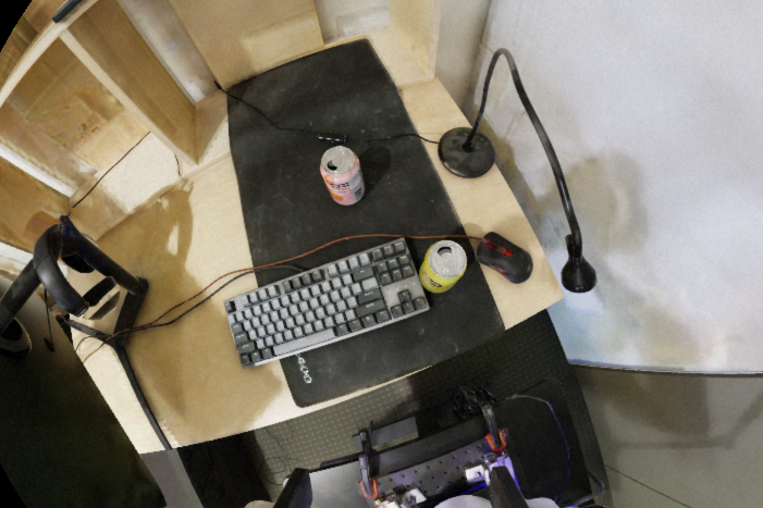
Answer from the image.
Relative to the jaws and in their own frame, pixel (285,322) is 0.197 metres left, 0.022 metres up and 0.373 metres forward.
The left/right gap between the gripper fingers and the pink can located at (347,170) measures 0.080 metres left.
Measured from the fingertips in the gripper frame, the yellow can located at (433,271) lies 0.047 metres right, 0.111 metres up and 0.286 metres forward.
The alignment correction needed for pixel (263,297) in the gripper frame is 0.235 metres left and 0.065 metres up.
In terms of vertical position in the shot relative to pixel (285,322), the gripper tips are further down.
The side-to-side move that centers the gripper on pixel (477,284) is 0.141 metres right.
